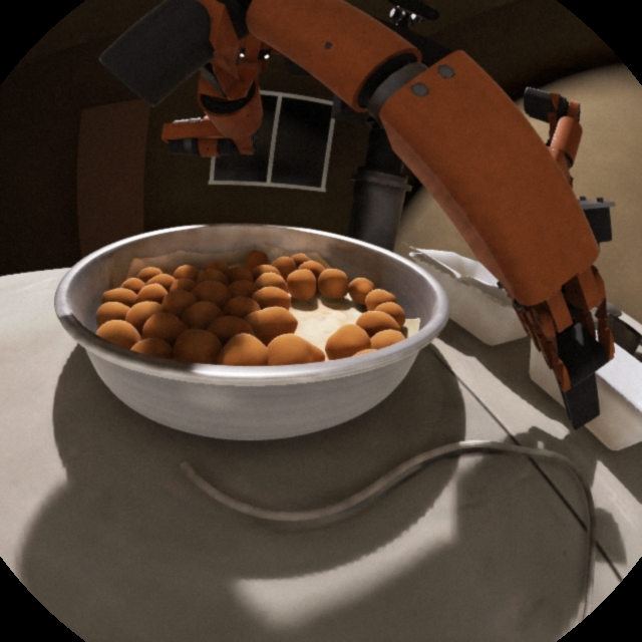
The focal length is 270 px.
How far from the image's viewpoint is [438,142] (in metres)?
0.062

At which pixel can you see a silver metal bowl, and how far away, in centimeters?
(267, 405), 9.0 centimeters

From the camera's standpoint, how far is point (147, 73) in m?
0.076

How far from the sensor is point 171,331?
136mm

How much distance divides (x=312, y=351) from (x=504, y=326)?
0.171 metres

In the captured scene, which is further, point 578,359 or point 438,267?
point 438,267

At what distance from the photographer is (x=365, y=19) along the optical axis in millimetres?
62

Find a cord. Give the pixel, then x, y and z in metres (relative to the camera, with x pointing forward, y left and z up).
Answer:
[410, 461], at (0.106, -0.040, -0.062)

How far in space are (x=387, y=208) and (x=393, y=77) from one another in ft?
1.941

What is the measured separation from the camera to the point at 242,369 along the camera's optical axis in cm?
7.5

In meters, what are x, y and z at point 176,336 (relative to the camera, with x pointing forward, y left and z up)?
(0.137, 0.080, -0.009)

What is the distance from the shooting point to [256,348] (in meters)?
0.129

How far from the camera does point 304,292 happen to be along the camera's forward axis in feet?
0.774

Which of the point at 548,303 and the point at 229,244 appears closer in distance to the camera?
the point at 548,303

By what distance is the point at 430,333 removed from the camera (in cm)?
11.0

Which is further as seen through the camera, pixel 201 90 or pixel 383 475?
pixel 201 90

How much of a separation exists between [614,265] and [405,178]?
1.140 m

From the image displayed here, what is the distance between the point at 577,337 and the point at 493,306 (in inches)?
4.35

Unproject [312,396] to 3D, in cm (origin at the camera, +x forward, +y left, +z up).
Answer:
(9.4, 0.3, -2.7)
